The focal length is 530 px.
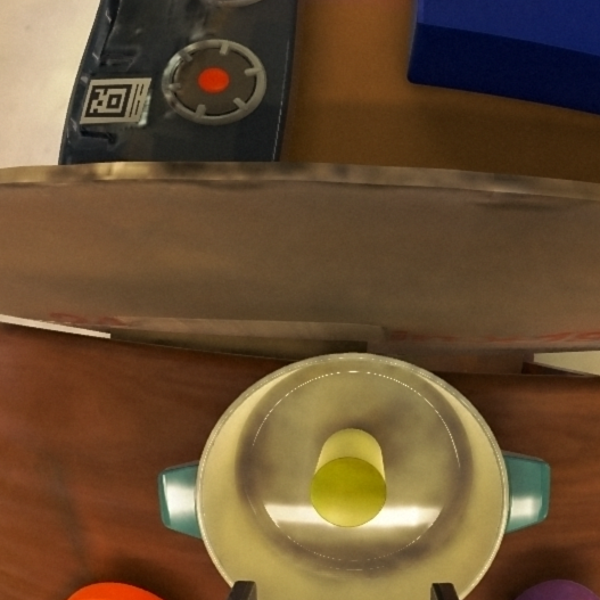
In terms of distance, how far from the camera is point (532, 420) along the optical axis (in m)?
0.25

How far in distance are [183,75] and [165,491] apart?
0.966ft

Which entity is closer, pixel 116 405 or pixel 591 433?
pixel 591 433

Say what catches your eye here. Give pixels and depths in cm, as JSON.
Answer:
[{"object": "yellow block", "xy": [347, 488], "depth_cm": 19.6}]

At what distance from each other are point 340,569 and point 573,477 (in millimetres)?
129

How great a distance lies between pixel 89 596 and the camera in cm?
24.0

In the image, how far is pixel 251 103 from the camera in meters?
0.36

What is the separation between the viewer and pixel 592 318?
203 millimetres

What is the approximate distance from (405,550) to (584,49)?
1.099ft

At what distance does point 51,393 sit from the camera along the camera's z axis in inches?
10.91

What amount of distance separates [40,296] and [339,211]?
6.61 inches

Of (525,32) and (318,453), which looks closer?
(318,453)

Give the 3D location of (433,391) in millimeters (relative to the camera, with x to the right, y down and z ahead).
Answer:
(63, 44, 247)

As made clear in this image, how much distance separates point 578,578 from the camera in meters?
0.24

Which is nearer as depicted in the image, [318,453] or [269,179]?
[269,179]

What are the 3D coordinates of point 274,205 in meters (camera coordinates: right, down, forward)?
(-0.006, -0.020, 0.114)

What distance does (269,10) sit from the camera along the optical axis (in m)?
0.36

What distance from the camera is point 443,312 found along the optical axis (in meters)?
0.20
